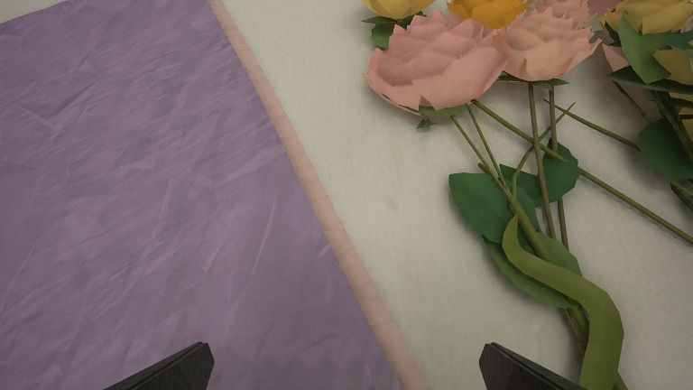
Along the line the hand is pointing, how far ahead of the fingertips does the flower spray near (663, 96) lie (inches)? 5.7 in
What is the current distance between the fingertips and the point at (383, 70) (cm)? 17.2 cm
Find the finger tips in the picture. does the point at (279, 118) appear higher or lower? Higher
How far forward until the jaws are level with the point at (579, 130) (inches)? 5.9 in
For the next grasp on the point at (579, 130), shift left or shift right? Right
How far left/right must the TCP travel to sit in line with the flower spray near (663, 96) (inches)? 7.6 in to the right
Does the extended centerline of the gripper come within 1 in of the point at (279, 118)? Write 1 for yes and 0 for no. 0
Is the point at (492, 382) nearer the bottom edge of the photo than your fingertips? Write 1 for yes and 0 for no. 1
